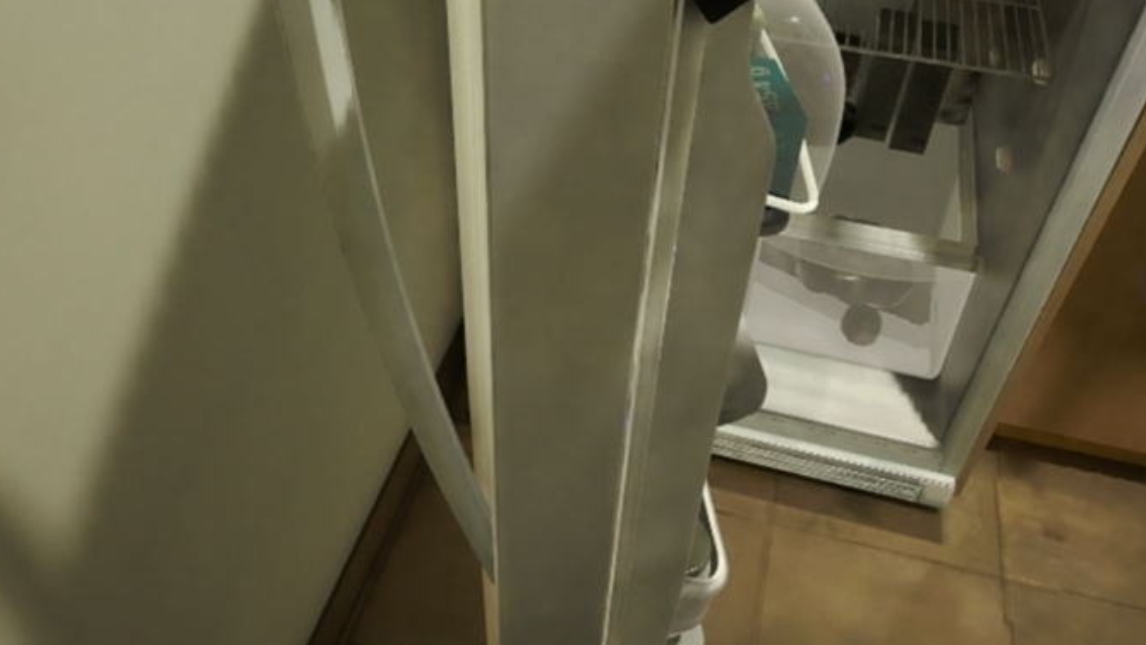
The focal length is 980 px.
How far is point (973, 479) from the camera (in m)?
1.586
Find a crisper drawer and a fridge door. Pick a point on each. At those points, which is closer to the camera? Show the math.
Crisper drawer: at (891, 299), depth ≈ 149.2 cm
Fridge door: at (594, 23), depth ≈ 32.4 cm
Depths: 32.4 < 149.2
Closer: fridge door
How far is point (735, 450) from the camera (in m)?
1.566
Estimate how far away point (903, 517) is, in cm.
152.8
